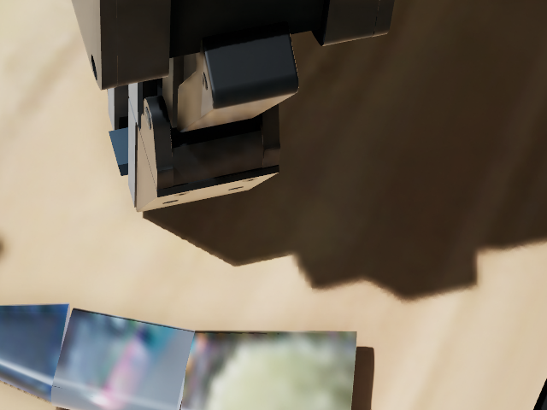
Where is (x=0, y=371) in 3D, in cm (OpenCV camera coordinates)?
(-5.7, 3.5, 44.4)

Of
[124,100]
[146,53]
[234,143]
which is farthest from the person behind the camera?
[124,100]

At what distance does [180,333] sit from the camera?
1.465ft

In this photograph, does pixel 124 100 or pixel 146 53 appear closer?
pixel 146 53

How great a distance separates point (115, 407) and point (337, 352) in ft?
0.158

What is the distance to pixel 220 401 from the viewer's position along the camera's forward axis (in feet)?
1.443

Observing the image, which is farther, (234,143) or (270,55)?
(234,143)

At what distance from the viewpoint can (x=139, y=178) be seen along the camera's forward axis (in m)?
0.452

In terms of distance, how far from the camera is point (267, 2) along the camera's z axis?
0.366 m

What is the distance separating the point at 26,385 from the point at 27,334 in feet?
0.036

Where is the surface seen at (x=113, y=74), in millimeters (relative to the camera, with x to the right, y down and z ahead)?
(-28, -23, 367)

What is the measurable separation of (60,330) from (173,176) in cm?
4.5

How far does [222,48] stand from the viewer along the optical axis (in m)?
0.371

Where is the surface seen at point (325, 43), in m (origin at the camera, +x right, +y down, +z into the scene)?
(0.009, -0.029, 0.378)

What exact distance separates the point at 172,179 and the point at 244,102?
0.057m

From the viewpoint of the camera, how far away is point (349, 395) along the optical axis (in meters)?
0.442

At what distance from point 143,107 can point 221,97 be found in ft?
0.195

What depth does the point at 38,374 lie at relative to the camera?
1.451ft

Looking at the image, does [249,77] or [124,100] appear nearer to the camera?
[249,77]

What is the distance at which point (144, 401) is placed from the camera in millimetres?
439

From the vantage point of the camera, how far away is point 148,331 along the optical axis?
446mm

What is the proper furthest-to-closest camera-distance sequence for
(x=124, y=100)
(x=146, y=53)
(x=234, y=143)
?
(x=124, y=100) > (x=234, y=143) > (x=146, y=53)
